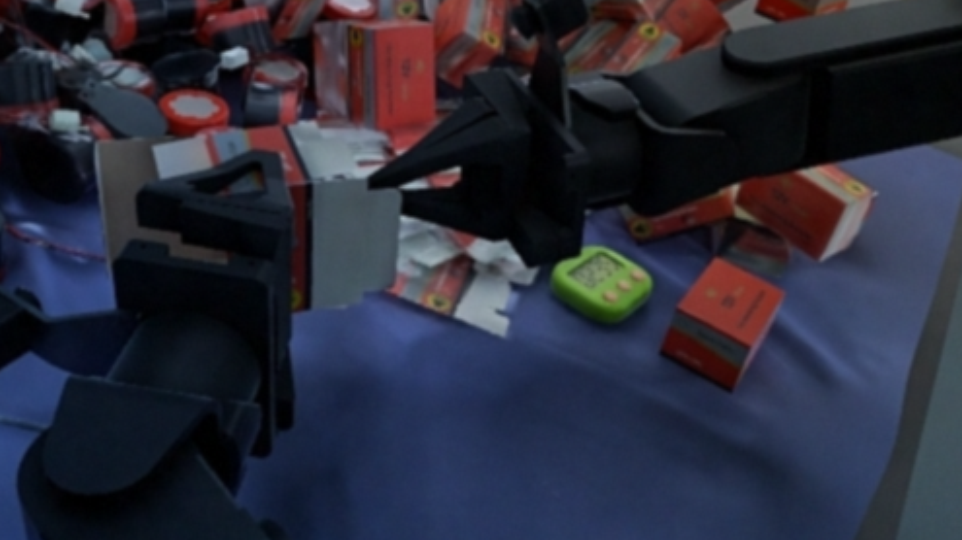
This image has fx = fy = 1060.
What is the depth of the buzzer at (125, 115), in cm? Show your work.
Physical span: about 6.6 cm
Endpoints: (75, 99), (167, 129)
Apparent span = sqrt((167 - 75)^2 + (129 - 99)^2) = 97 px
Distance = focal length * physical span / apparent span = 1060 * 6.6 / 97 = 72.1 cm
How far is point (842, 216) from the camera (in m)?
0.764
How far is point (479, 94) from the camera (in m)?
0.568
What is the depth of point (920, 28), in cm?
58.9
